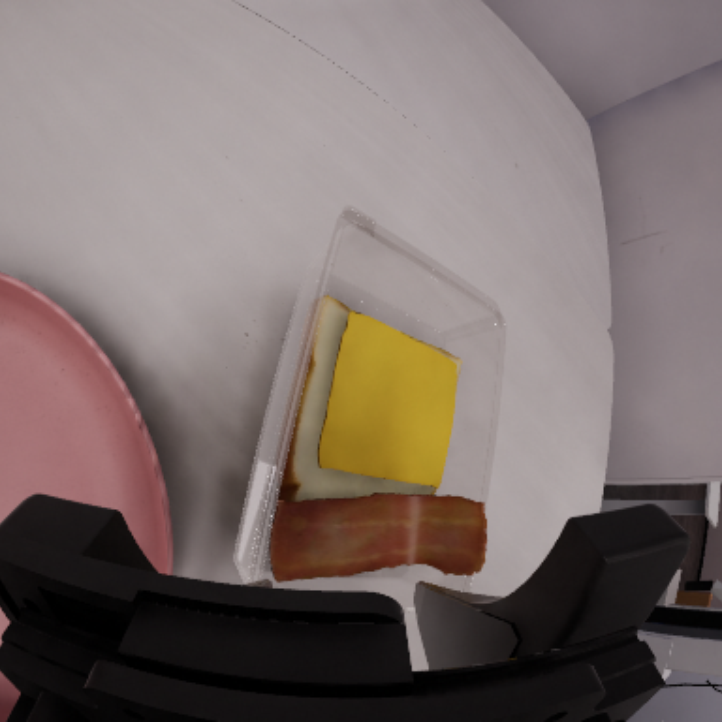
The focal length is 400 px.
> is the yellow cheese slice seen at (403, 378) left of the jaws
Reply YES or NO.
NO
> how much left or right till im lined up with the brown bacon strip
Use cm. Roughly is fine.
Just about 2 cm to the right.
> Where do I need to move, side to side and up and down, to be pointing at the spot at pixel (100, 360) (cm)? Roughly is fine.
Jog 10 cm to the left and 9 cm up.
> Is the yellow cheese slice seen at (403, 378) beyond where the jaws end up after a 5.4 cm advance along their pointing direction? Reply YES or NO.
YES
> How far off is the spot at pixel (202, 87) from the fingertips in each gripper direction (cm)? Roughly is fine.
10 cm to the left, 24 cm up and 15 cm forward, relative to the hand.
